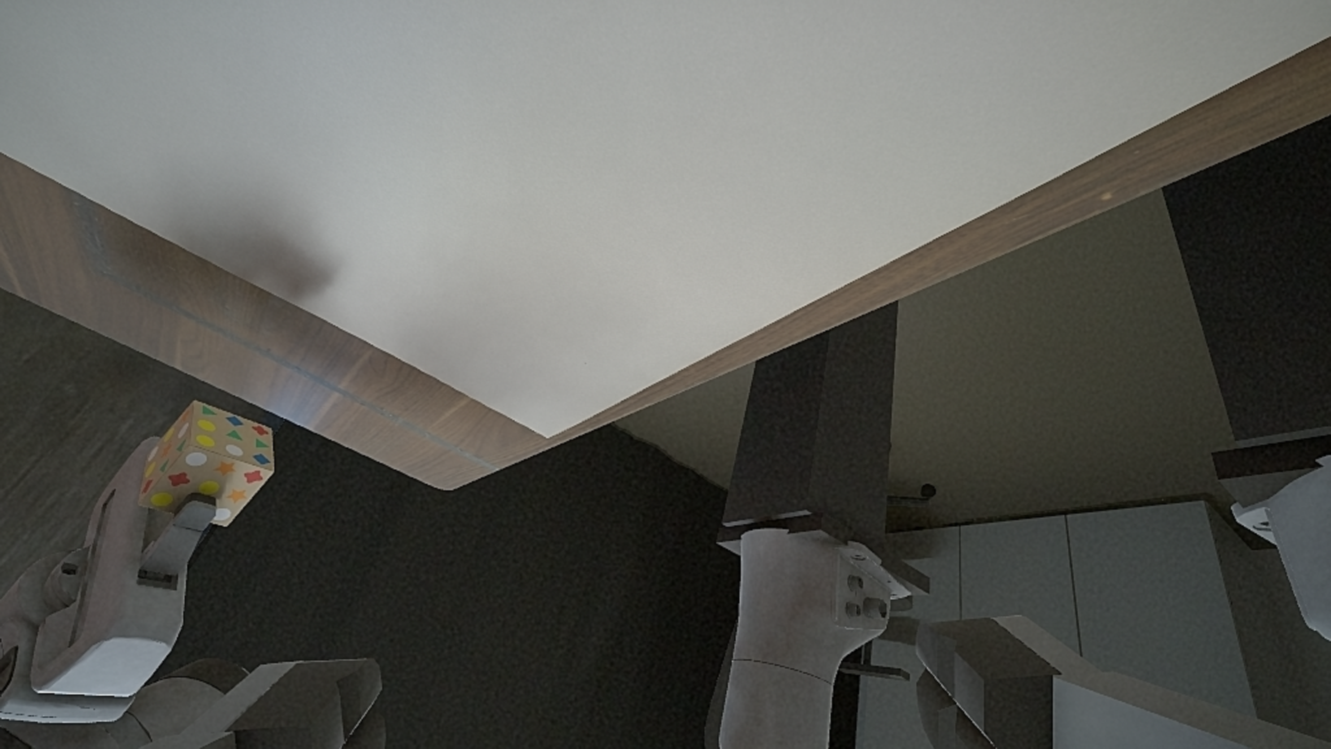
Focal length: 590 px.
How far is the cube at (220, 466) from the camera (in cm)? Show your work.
Physical size ≈ 8.2 cm
Edges: (152, 449), (268, 478)
Size in the image = √((268 - 152)² + (478 - 449)²) = 120 px
Distance = focal length · physical size / size in the image = 590 · 8.2 / 120 = 40.3 cm
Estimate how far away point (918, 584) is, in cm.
71.0
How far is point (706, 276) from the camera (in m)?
0.359
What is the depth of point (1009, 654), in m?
0.075
